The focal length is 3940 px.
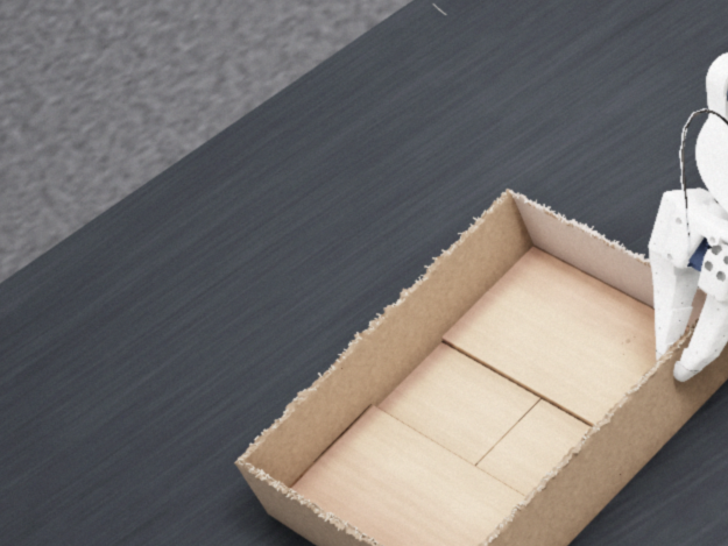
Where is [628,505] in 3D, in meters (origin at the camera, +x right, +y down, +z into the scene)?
(0.141, 0.125, 2.107)

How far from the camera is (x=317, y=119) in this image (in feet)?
7.833

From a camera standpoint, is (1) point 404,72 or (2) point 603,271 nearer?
(2) point 603,271

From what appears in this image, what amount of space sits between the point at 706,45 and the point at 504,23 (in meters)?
0.137

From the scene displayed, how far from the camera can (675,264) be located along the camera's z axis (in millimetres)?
2078

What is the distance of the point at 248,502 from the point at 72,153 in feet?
3.195

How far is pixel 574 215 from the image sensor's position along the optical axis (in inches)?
89.11

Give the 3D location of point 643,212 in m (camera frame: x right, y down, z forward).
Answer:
(0.160, -0.035, 2.248)

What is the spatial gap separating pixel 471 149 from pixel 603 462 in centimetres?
29.6

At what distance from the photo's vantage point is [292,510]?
7.017ft

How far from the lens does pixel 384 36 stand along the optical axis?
241.8 centimetres

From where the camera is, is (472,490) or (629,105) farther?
(629,105)

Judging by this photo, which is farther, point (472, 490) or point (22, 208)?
point (22, 208)

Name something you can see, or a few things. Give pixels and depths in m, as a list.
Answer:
- brown cardboard box (449, 459): 2.160 m

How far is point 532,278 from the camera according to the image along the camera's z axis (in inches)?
87.79

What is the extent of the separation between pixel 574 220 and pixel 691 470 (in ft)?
0.551

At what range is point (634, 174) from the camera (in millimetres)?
2271

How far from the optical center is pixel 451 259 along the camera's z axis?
220.6 centimetres
